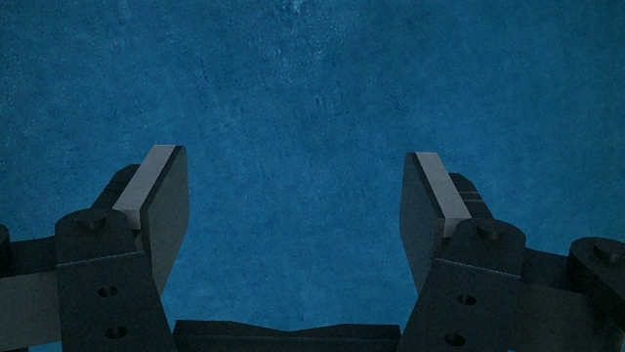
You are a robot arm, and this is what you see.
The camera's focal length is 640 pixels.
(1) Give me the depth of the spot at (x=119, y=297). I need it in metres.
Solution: 0.082 metres
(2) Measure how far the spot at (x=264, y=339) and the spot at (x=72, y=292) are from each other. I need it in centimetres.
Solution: 2.5 centimetres
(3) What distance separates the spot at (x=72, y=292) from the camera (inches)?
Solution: 3.2 inches
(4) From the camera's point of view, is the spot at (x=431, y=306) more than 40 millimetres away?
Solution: Yes
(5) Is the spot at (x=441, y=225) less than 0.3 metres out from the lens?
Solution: Yes
